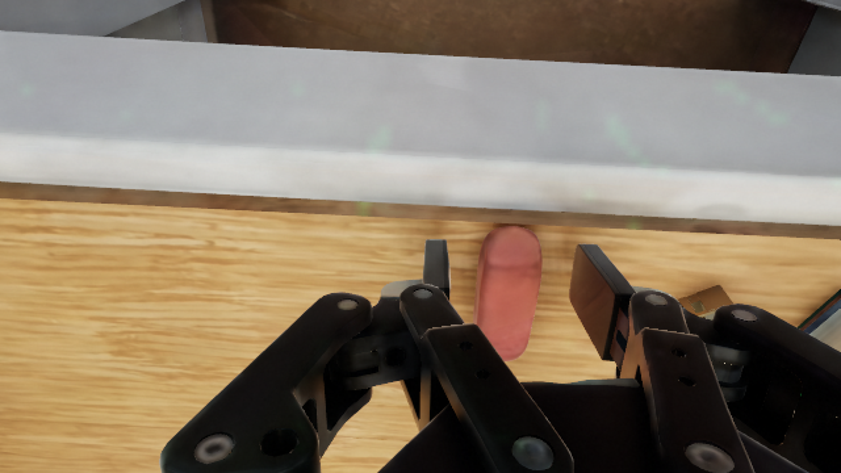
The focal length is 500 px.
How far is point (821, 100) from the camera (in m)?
0.24
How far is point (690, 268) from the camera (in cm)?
18.6
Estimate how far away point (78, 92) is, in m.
0.21
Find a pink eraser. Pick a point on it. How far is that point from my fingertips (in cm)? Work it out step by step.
Where the fingertips would meet: pixel (506, 265), depth: about 17.2 cm
Pink eraser: pixel (521, 271), depth: about 17.3 cm
Ahead = object depth - fingertip depth = 17.3 - 17.2 = 0.1 cm
Right of the fingertips: about 0.5 cm
Down from the fingertips: about 0.2 cm
Straight-line distance = sqrt(ahead^2 + right^2 + down^2) = sqrt(0.1^2 + 0.5^2 + 0.2^2) = 0.5 cm
